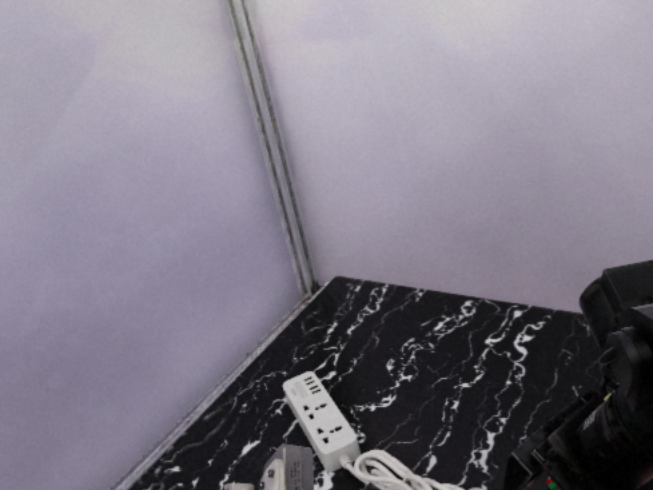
- how far past the white power strip near <315, 414> is point <413, 317>, depth-wise
a: 5.1 inches
b: 7.7 inches
- b: 7.7 inches
- Given point <279, 257> and point <20, 235>, return the one closer to the camera.
a: point <279, 257>
b: point <20, 235>
- b: point <20, 235>
- Is point <218, 170> more distant from the camera than 78 inches?
a: No
b: Yes
- a: No
- Which sits further from the lens, point <394, 479> or point <294, 128>?
a: point <294, 128>
b: point <394, 479>
- a: point <294, 128>
- distance camera point <512, 438>
a: 15.3 inches
b: 31.8 inches
- b: 31.8 inches
- Estimate the distance that separates the white power strip near <315, 414> and point <394, 479>.
a: 6.1 inches
b: 3.6 inches
- a: 6.1 inches
